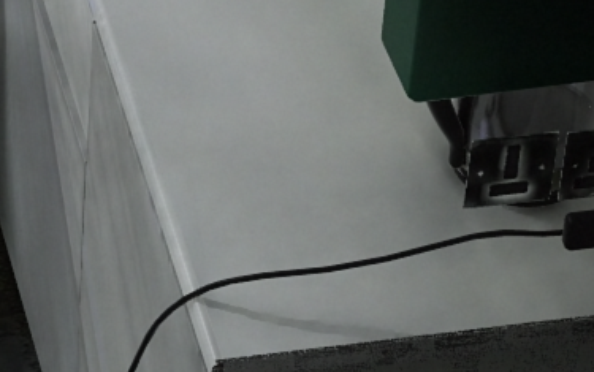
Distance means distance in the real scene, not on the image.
d(pixel (x=8, y=247), pixel (x=493, y=368)): 1.2 metres
pixel (x=26, y=364) → pixel (x=192, y=67) length: 1.0 metres
distance camera to pixel (x=19, y=15): 5.0 metres
distant one of pixel (x=113, y=70), pixel (x=8, y=247): pixel (x=8, y=247)
farther from camera (pixel (x=26, y=364) vs pixel (x=192, y=67)): pixel (x=26, y=364)
pixel (x=493, y=368) camera depth: 4.2 metres
distance camera to pixel (x=295, y=43): 4.4 metres
